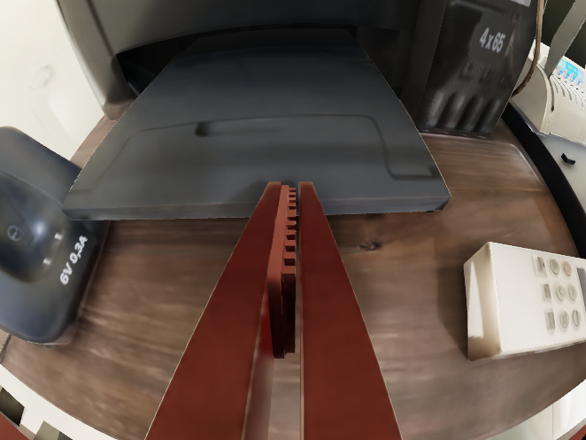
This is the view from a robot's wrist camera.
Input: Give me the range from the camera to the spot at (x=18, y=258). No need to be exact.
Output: The depth is 8 centimeters.
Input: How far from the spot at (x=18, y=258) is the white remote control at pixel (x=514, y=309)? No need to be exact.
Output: About 24 centimeters.
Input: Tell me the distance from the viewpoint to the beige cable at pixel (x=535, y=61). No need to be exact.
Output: Somewhere near 10 centimeters.
